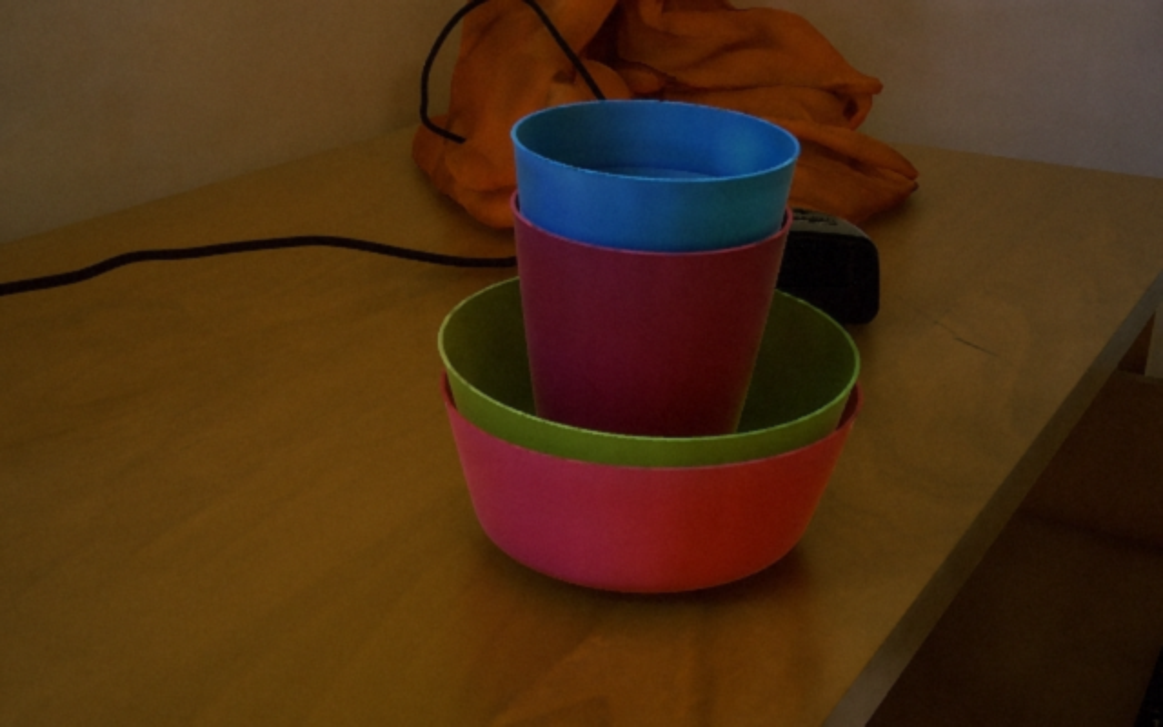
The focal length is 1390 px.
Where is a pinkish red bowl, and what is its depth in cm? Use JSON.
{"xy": [518, 486], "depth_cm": 36.3}
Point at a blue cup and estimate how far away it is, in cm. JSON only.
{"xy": [613, 146], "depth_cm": 40.8}
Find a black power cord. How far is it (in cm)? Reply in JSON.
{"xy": [513, 260], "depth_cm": 64.1}
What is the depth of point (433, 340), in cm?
55.7
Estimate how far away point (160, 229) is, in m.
0.693
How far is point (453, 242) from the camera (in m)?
0.680
